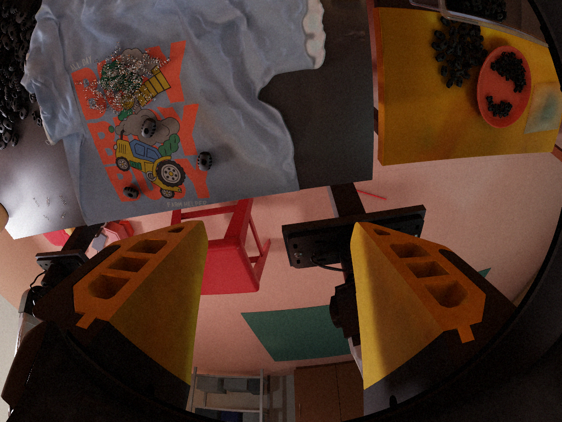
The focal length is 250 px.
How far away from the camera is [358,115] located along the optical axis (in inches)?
9.41

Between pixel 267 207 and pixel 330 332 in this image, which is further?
pixel 330 332

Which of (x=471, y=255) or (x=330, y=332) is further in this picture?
(x=330, y=332)

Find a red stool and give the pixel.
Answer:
(223, 268)

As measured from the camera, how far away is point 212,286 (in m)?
0.789

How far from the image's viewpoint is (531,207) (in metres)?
0.923

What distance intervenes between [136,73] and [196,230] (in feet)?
0.681

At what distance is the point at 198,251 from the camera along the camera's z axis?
93mm

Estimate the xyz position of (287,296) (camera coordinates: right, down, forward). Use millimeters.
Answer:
(34, 461, 1302)

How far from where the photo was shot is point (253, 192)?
11.78 inches

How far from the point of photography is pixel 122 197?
0.984ft

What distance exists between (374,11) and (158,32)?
13.44 inches

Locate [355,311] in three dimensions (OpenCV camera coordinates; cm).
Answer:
(7.5, 10.1, 23.3)

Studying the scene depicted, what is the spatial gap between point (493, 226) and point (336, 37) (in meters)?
1.371

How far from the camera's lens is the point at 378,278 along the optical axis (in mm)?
71

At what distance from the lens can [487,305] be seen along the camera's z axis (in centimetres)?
4.1

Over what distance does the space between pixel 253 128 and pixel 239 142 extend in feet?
0.075

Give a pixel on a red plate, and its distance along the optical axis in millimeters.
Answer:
(510, 71), 296 millimeters

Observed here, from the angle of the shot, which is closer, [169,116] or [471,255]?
[169,116]
